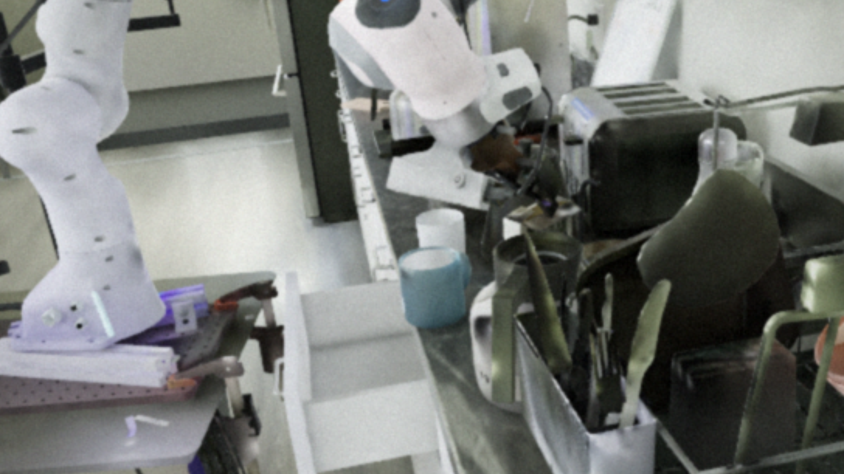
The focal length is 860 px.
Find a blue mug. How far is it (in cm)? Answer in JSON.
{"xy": [439, 270], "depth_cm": 110.1}
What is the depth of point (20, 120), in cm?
110.3
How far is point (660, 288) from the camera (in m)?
0.637
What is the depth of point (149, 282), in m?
1.333
